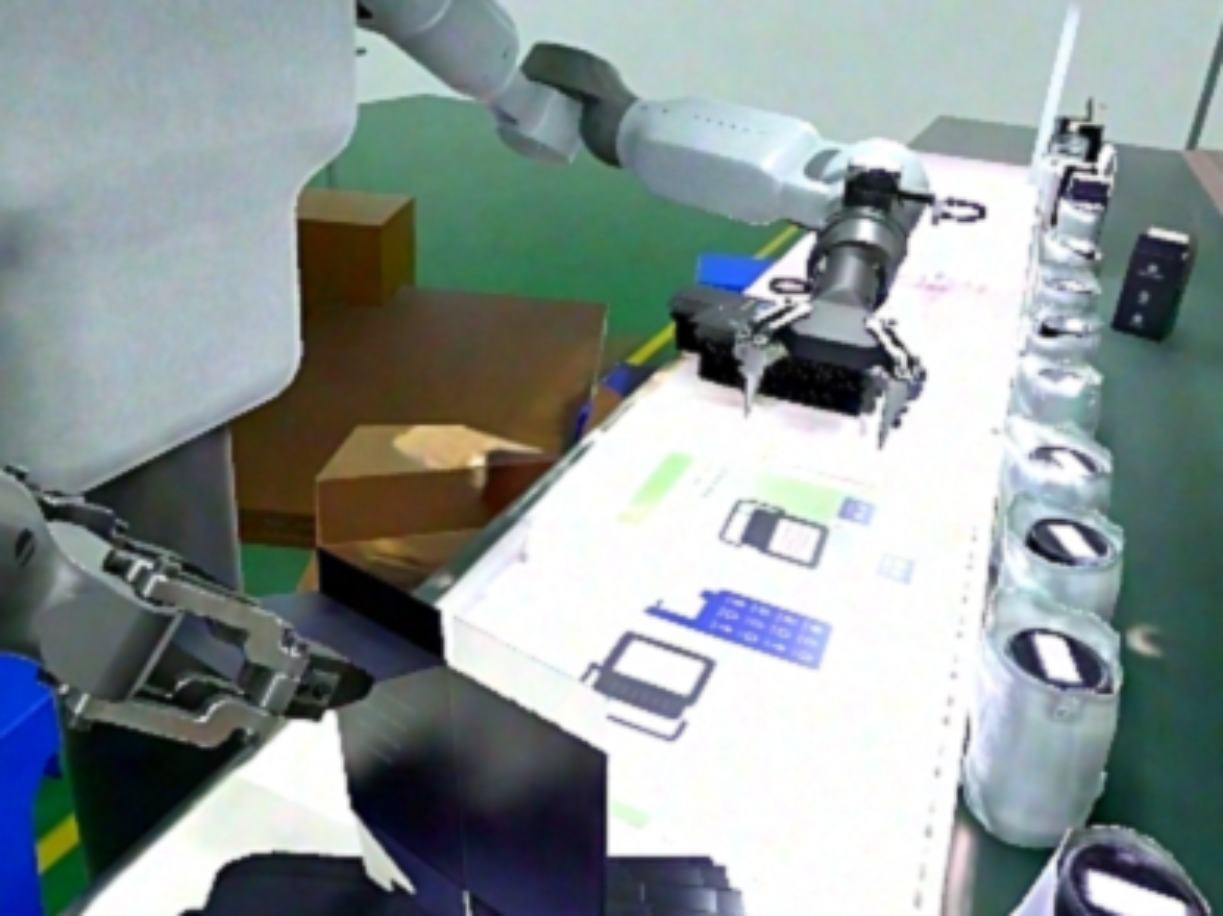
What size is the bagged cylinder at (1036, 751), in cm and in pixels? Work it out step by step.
True size: about 15.3 cm
Endpoints: (1026, 847), (1054, 603)
Size in pixels = sqrt((1054 - 1026)^2 + (847 - 603)^2) = 246 px
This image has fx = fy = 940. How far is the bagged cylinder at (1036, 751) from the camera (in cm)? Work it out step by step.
Distance from the camera = focal length * true size / size in pixels = 940 * 15.3 / 246 = 58.5 cm
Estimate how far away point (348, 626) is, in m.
0.378
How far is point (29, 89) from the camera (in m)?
0.415
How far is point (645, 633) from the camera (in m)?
0.744
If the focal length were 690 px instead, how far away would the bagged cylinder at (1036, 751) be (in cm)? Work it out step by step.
Distance from the camera = focal length * true size / size in pixels = 690 * 15.3 / 246 = 42.9 cm
